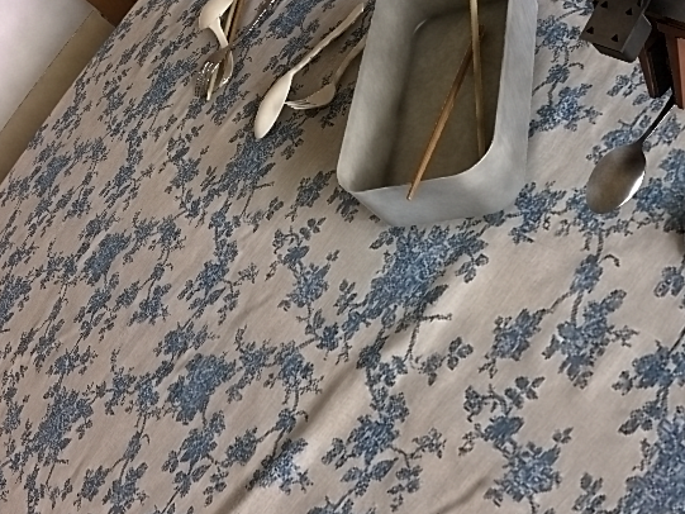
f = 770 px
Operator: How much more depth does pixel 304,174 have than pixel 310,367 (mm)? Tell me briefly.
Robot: Close to 99 mm.
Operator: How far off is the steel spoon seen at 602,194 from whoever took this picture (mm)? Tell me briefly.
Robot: I'd estimate 410 mm.
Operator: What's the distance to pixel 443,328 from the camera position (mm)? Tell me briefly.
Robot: 506 mm.
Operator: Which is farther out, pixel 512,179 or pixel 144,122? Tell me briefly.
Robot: It would be pixel 144,122.
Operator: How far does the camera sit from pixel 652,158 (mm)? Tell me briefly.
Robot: About 468 mm.
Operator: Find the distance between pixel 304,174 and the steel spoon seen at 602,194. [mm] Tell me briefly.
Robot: ~306 mm
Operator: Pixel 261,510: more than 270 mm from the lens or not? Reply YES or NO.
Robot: YES
